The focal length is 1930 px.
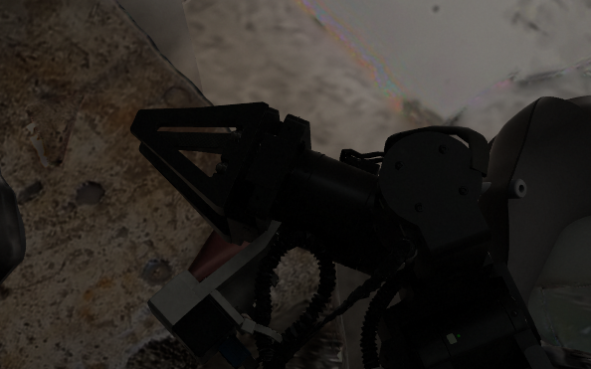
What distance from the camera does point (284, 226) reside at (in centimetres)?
113.1

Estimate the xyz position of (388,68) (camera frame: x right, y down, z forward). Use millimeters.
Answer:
(99, -124, 2057)

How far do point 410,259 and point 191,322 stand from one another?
0.487 ft

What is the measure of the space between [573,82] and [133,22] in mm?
599

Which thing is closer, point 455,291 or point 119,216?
point 455,291

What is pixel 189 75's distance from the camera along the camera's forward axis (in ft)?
6.378

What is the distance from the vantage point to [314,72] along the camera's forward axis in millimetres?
2061

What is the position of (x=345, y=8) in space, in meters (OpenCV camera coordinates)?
(0.055, -0.193, 2.108)

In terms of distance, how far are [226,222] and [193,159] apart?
1.176 ft

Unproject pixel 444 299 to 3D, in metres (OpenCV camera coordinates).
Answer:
(0.086, 0.067, 1.114)

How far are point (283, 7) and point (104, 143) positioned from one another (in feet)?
2.008

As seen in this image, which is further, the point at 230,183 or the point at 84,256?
the point at 84,256

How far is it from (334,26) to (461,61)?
0.145 metres

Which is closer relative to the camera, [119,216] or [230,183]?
[230,183]

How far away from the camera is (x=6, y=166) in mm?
1535

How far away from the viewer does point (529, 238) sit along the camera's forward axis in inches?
69.15

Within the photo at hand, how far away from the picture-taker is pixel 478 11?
82.42 inches

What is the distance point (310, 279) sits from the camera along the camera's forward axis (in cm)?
145.6

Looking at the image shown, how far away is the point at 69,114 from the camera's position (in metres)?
1.560

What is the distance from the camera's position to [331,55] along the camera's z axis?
2.072m

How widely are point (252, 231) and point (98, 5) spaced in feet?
1.780
